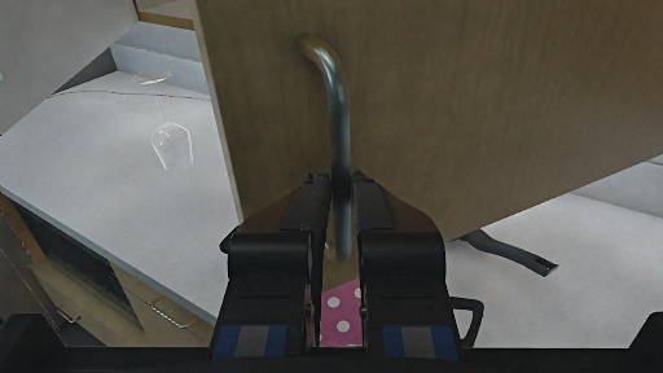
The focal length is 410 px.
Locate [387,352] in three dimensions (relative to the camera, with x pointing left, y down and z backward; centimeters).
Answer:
(-1.0, 3.0, -7.5)

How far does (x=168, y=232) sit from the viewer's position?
791 mm

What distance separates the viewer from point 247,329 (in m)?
0.080

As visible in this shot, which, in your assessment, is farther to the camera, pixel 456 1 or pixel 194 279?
pixel 194 279

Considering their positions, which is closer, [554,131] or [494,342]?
[554,131]

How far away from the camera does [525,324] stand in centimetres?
59.8

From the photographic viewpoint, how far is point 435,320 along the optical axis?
0.265ft

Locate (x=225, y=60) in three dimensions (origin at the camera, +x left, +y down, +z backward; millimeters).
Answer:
(39, -46, -152)

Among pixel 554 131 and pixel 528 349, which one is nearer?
pixel 528 349

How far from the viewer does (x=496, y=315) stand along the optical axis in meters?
0.613

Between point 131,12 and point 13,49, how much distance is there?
348 mm

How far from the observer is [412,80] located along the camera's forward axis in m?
0.195

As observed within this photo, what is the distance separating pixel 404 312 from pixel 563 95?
227 millimetres

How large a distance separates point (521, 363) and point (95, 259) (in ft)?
3.956

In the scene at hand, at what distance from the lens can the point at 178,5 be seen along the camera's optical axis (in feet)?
2.635

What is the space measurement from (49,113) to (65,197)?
1.681 feet

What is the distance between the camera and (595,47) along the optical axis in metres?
0.241

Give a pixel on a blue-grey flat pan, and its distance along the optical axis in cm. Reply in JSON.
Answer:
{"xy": [484, 240], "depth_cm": 67.7}

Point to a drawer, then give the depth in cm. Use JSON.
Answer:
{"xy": [80, 317], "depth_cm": 142.6}
